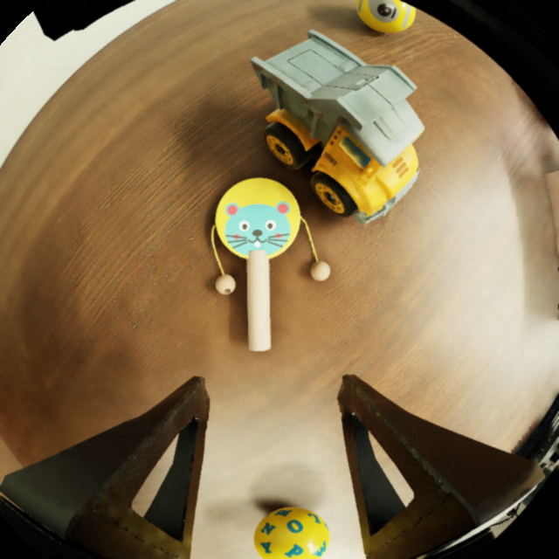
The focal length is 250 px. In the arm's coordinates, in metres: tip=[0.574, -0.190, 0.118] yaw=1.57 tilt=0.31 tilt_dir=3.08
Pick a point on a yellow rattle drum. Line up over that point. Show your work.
Yellow rattle drum: pixel (246, 213)
Going straight down, the gripper lands at: (271, 344)
Error right in the picture ≈ -0.014 m
Error up in the picture ≈ 0.082 m
Picture right, in the arm's axes = (cos(yaw), sin(yaw)) = (cos(1.57), sin(1.57)) = (0.001, 1.000)
Picture up, in the arm's axes = (-sin(yaw), cos(yaw)) = (-1.000, 0.001)
Move = error right × picture right + error up × picture up = -0.014 × (0.001, 1.000) + 0.082 × (-1.000, 0.001) = (-0.082, -0.014) m
Goal = tip + move = (0.574, -0.190) + (-0.082, -0.014) = (0.492, -0.204) m
Length of the move = √((-0.082)² + (-0.014)²) = 0.083 m
Lined up before moving (within 0.02 m)? 0.083 ≥ 0.02, so no
